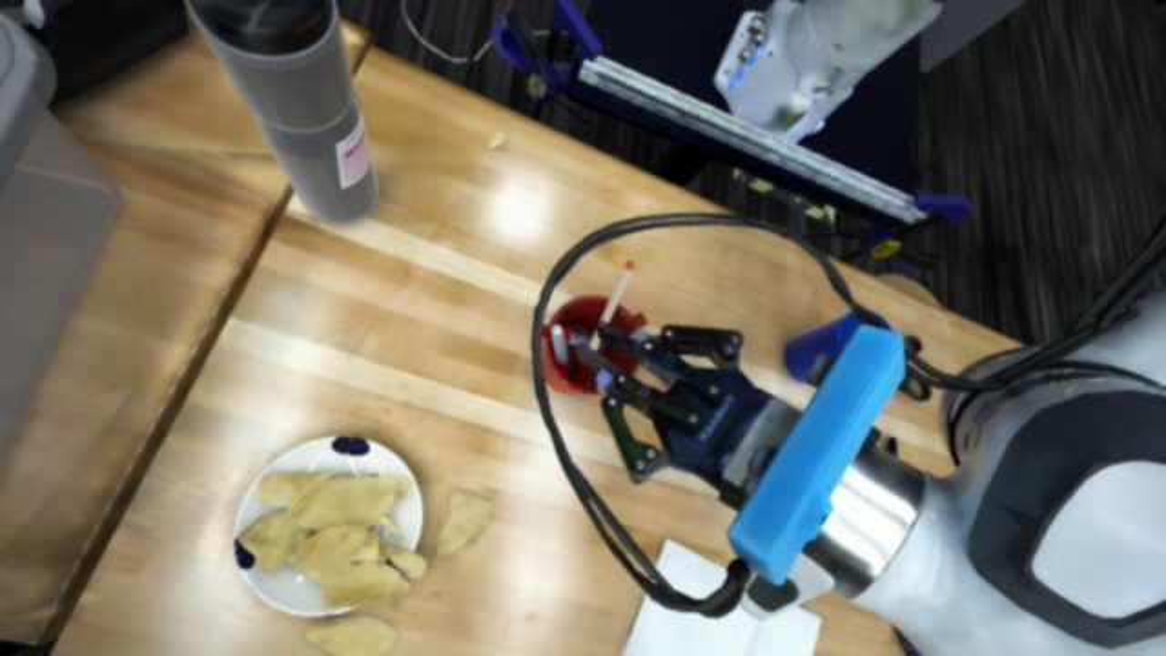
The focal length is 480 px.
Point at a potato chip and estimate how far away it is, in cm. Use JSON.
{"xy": [332, 494], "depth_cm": 39.7}
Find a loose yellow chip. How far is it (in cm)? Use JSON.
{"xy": [463, 509], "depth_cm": 44.1}
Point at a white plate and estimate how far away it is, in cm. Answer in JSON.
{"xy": [306, 596], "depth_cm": 38.1}
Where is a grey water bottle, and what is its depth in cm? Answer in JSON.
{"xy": [327, 141], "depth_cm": 33.7}
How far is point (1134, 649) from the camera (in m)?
0.21
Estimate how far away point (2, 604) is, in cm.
34.2
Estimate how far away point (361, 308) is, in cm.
45.3
